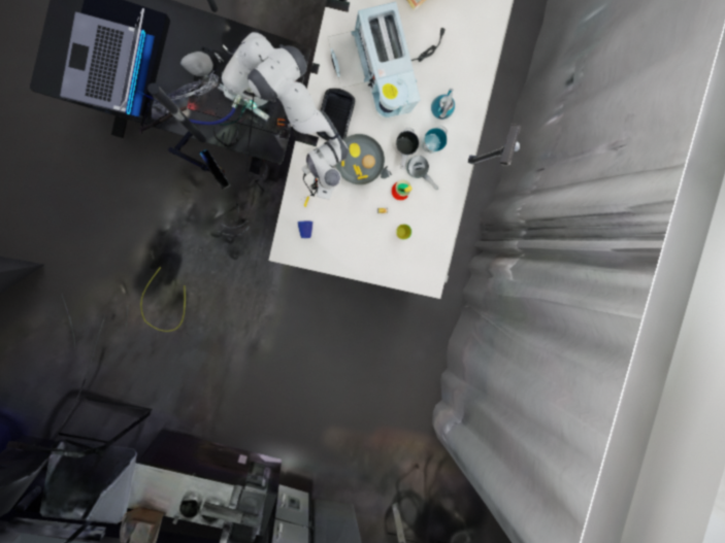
Prompt: Give me the range from the camera to the black pot at (403, 141). Tell me briefly.
Response: It's about 2.14 metres away.

Prompt: Depth order question: does the large grey plate at (365, 149) come after the spot at pixel (318, 298) going away from the camera?
Response: No.

Prompt: Let me know the depth of the light blue toaster oven at (393, 82). Tell me briefly.
Response: About 1.91 metres from the camera.

Prompt: The laptop at (89, 78) is how far from the camera? Tell me briefly.
Response: It's 1.89 metres away.

